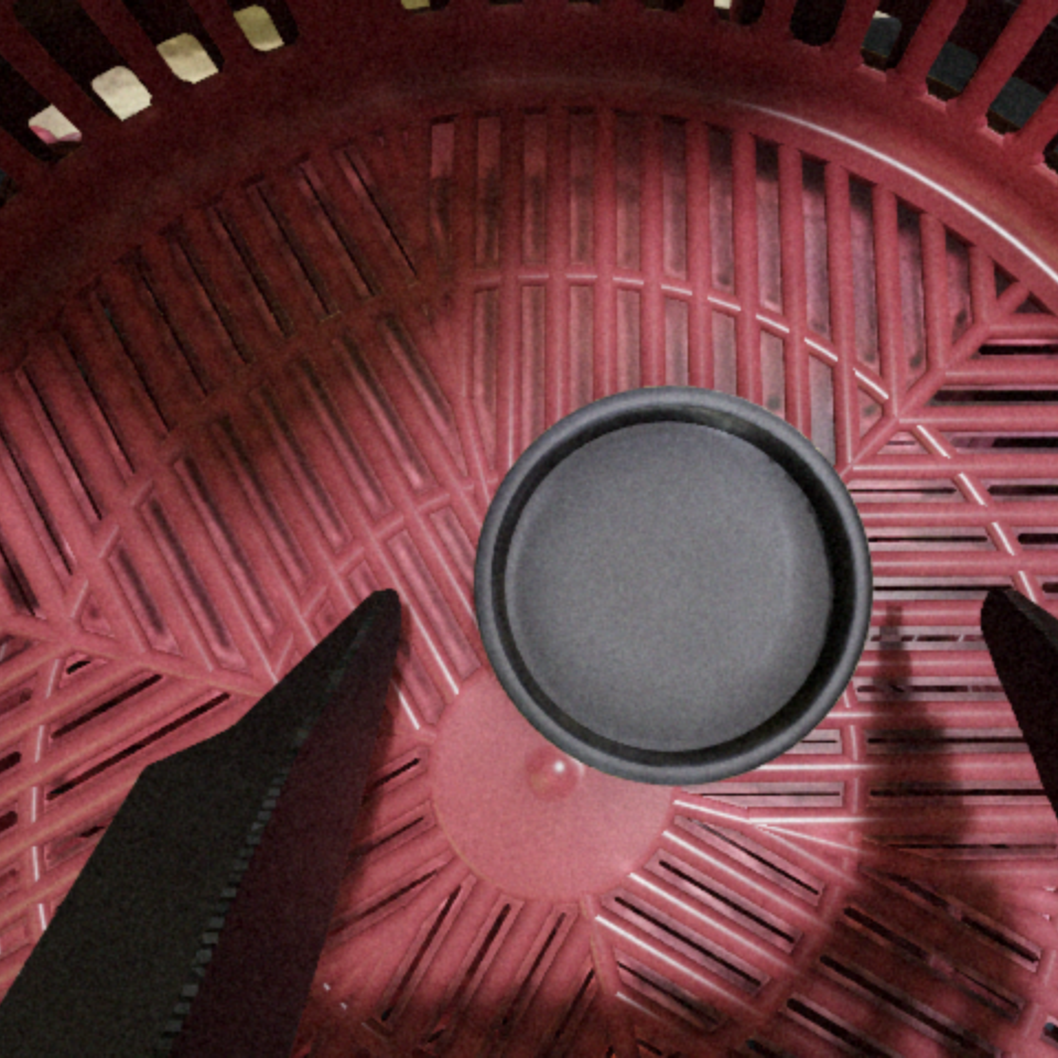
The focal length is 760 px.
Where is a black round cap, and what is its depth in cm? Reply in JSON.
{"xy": [752, 596], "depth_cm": 11.4}
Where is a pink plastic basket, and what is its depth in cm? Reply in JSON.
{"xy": [787, 223], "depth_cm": 13.4}
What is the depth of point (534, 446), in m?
0.108
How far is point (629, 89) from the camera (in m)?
0.137
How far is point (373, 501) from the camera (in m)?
0.129
